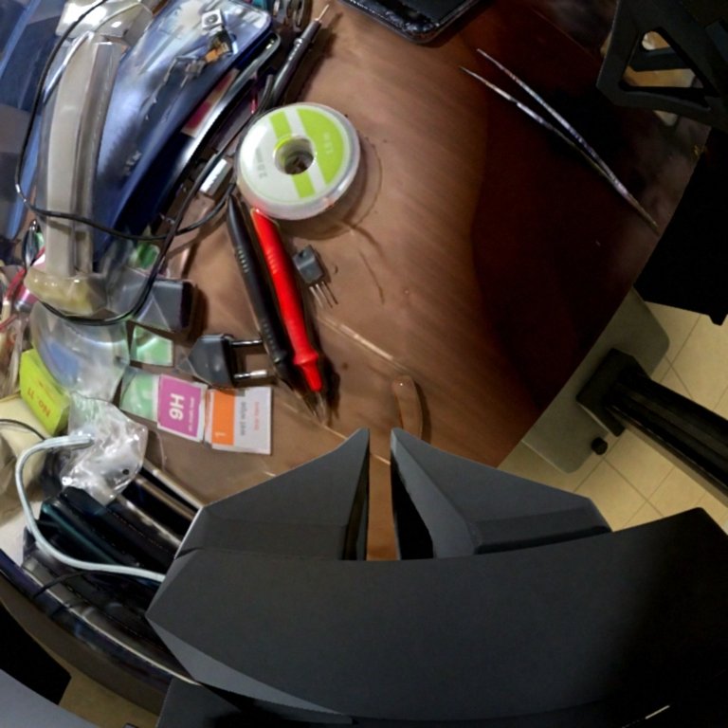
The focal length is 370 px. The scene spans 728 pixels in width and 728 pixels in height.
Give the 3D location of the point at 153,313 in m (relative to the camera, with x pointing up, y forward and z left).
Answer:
(0.026, 0.170, 0.110)

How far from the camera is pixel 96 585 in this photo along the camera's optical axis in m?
0.141

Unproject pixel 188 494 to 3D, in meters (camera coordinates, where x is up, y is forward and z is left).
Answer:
(-0.086, 0.214, 0.116)

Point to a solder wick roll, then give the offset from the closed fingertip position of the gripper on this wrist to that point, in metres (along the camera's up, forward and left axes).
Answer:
(305, 182), offset (0.109, 0.040, 0.032)

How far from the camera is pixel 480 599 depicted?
0.029 m

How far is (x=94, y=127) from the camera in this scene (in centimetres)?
10.6

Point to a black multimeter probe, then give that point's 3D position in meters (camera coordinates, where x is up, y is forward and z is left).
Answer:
(261,303), at (0.029, 0.173, 0.050)

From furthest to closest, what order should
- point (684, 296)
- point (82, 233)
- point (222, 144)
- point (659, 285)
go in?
1. point (659, 285)
2. point (684, 296)
3. point (222, 144)
4. point (82, 233)

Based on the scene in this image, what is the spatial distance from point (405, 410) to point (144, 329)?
6.07 inches

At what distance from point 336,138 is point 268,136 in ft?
0.105

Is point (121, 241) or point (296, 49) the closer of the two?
point (296, 49)

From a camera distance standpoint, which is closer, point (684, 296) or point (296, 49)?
point (296, 49)

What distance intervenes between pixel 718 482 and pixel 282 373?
1.991ft

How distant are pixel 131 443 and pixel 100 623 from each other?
10.9 cm

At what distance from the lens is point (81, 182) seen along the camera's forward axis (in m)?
0.120

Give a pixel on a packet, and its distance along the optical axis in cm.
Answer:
(139,385), 19.4 cm

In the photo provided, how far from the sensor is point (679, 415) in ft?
1.566

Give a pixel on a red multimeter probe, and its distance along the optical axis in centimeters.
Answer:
(282, 283), 17.0 centimeters

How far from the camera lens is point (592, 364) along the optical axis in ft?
2.427

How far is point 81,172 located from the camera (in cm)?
11.7

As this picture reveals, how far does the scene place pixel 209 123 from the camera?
147 mm
